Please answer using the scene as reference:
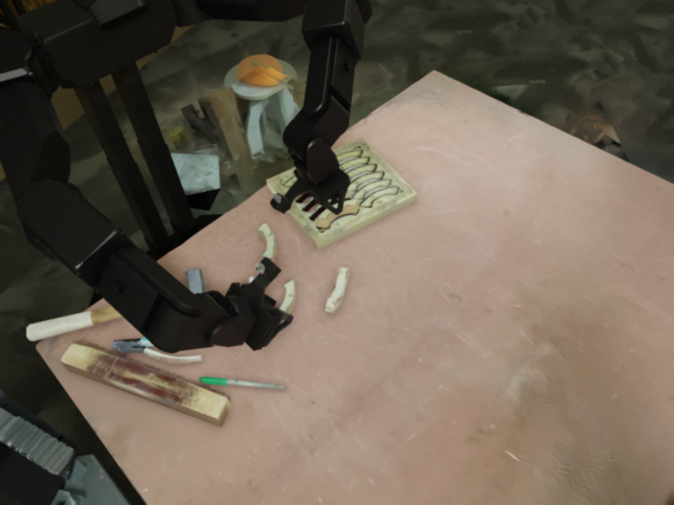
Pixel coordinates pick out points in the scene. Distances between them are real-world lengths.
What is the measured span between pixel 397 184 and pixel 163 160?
0.684 meters

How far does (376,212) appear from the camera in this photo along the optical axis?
1091 millimetres

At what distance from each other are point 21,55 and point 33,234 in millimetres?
378

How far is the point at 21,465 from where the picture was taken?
0.851 meters

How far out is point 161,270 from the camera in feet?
2.578

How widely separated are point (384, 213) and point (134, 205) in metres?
0.775

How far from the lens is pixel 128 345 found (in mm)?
937

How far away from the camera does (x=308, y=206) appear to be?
44.02 inches

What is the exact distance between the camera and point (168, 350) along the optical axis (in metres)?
0.753

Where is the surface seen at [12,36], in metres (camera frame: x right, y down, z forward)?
(-0.576, -0.385, 0.979)

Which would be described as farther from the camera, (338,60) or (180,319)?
(338,60)

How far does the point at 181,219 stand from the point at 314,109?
87.5 cm

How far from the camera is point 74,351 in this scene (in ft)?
2.961

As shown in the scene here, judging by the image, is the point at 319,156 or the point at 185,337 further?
the point at 319,156

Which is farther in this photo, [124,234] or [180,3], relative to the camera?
[180,3]

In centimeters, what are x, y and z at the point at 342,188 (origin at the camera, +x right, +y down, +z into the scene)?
(1.0, -11.5, 99.6)

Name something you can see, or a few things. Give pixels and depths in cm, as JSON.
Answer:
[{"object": "steel hammer", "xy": [36, 333], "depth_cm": 94.7}, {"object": "curved numbered block", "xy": [290, 306], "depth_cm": 96.2}, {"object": "white handled pliers", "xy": [122, 346], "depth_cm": 93.6}, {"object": "long wooden block", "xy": [220, 407], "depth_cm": 83.4}, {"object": "grey ridged strip", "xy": [44, 451], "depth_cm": 78.0}]

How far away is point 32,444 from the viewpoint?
789 millimetres
